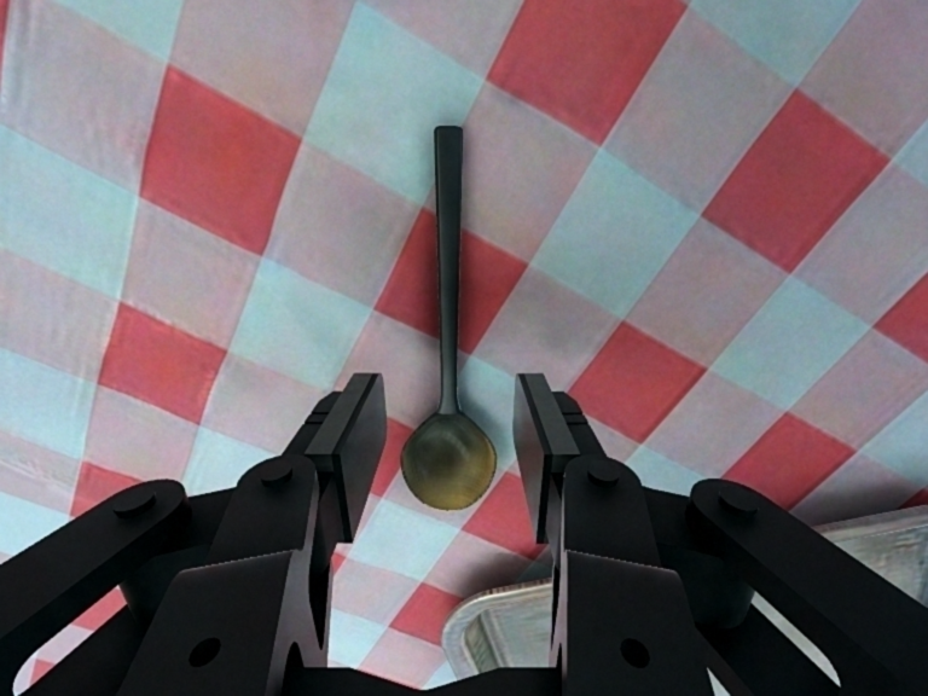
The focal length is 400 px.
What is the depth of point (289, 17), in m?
0.110
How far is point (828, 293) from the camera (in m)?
0.140
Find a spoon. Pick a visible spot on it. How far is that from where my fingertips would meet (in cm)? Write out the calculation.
Where the fingertips would meet: pixel (448, 414), depth ≈ 10.5 cm
Spoon: pixel (465, 459), depth ≈ 16.2 cm
Ahead = object depth - fingertip depth = 16.2 - 10.5 = 5.7 cm
Right of the fingertips ≈ 0.5 cm
Down from the fingertips ≈ 2.8 cm
Straight-line distance = sqrt(ahead^2 + right^2 + down^2) = sqrt(5.7^2 + 0.5^2 + 2.8^2) = 6.4 cm
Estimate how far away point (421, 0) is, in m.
0.109
